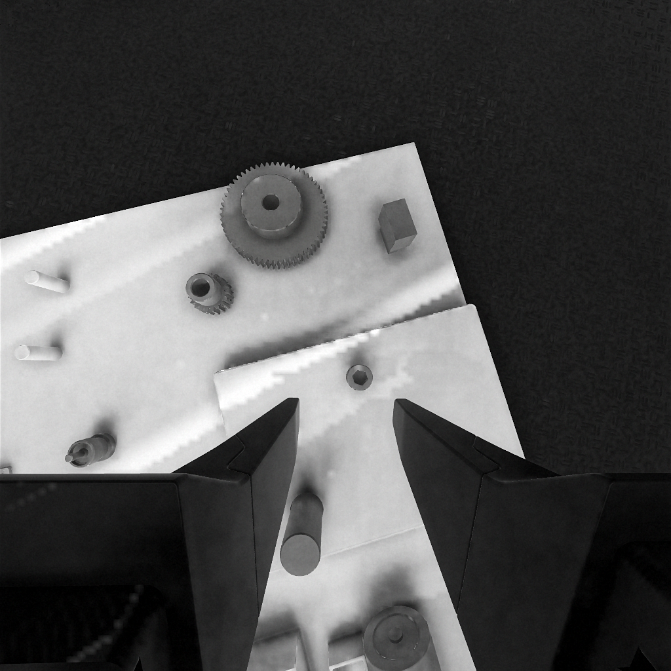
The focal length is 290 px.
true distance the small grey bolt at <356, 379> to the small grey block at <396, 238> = 0.077 m.
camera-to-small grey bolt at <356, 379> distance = 0.149 m.
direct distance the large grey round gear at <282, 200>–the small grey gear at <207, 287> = 0.065 m.
